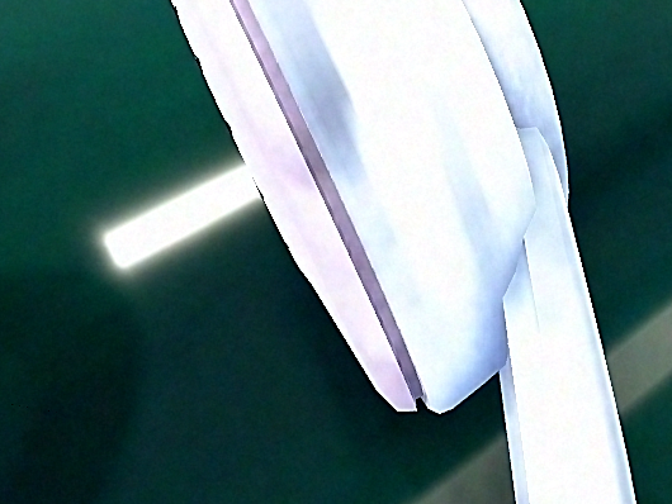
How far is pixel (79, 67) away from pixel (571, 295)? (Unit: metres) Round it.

0.17 m

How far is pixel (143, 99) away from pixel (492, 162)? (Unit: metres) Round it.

0.15 m

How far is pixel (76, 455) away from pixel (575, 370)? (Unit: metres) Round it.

0.10 m

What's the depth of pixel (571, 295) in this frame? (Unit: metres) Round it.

0.08 m

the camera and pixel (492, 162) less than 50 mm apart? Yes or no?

No

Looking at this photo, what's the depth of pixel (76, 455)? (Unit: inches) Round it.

6 in

